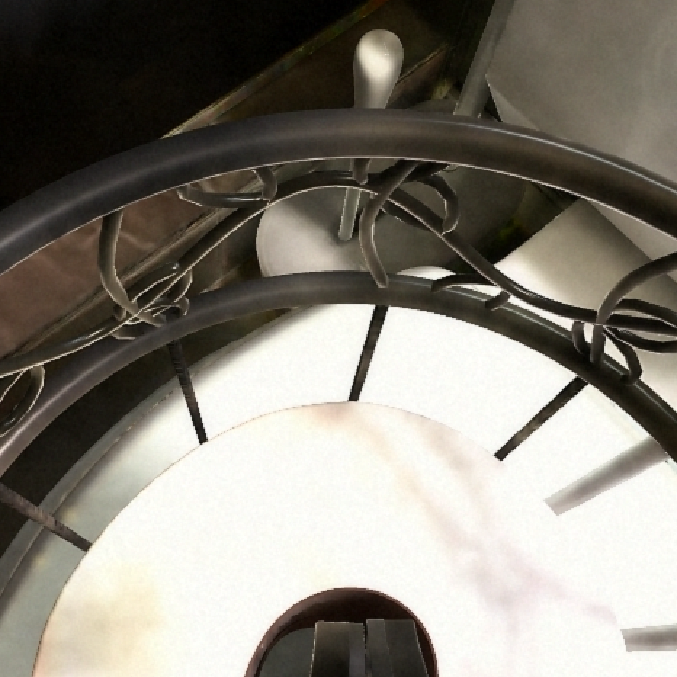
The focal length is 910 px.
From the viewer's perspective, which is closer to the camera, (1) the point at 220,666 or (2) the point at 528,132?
(2) the point at 528,132

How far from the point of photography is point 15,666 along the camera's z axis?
18.01 inches

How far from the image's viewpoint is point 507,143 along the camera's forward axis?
0.12 m

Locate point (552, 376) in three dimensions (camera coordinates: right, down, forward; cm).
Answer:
(12.4, 2.2, 52.8)

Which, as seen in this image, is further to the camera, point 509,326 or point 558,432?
point 558,432

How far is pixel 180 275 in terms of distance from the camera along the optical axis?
14.9 centimetres

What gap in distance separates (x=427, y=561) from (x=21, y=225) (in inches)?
5.41

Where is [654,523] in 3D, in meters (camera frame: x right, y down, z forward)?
(0.173, 0.102, 0.503)

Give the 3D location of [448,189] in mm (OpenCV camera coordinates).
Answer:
(16, -22, 135)

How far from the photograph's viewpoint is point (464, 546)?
21.6 centimetres

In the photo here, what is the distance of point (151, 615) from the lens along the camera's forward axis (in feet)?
0.68

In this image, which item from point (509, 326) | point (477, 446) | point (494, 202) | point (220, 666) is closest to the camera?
point (509, 326)

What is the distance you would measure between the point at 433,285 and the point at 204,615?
9.5 centimetres

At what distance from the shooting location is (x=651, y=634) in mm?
217

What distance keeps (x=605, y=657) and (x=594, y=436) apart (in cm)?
31.9

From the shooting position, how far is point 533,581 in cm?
21.5

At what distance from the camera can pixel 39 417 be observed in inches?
6.23

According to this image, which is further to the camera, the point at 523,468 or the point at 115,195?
the point at 523,468

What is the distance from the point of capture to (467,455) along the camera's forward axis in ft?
0.73

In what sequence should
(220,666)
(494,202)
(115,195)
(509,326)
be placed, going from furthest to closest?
1. (494,202)
2. (220,666)
3. (509,326)
4. (115,195)

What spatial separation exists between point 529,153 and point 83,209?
5.8cm

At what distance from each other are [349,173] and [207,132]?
0.081 ft

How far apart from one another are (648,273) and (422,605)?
0.354ft
